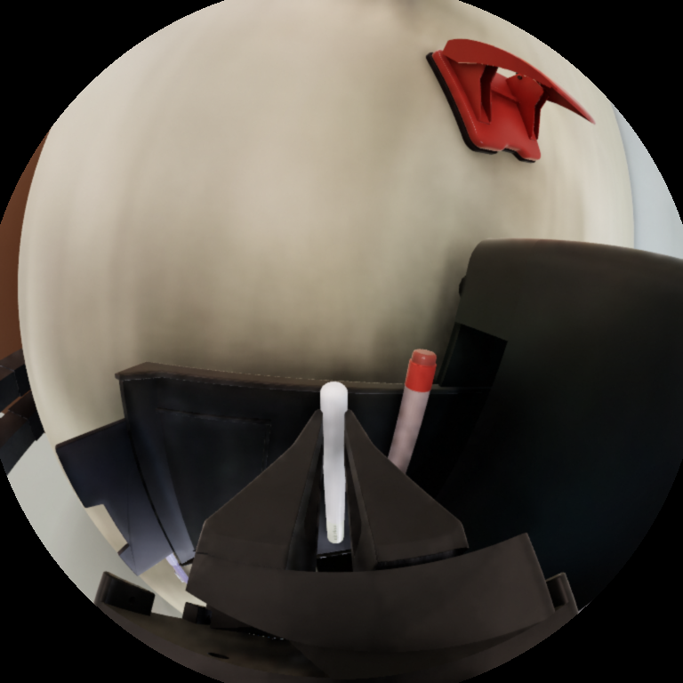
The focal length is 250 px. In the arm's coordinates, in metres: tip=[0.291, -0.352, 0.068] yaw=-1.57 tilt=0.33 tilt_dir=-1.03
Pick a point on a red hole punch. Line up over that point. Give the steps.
Red hole punch: pixel (512, 117)
Where the gripper would land: (331, 415)
Error right in the picture ~ 0.155 m
Error up in the picture ~ 0.214 m
Picture right, in the arm's axes = (cos(yaw), sin(yaw)) = (cos(-1.57), sin(-1.57)) = (0.001, -1.000)
Picture up, in the arm's axes = (-sin(yaw), cos(yaw)) = (1.000, 0.001)
Move = error right * picture right + error up * picture up = 0.155 * (0.001, -1.000) + 0.214 * (1.000, 0.001) = (0.214, -0.155) m
New position = tip + move = (0.291, -0.352) + (0.214, -0.155) = (0.505, -0.507) m
Distance to move = sqrt(0.214**2 + (-0.155)**2) = 0.264 m
Already lined up (within 0.02 m)? 0.264 >= 0.02, so no
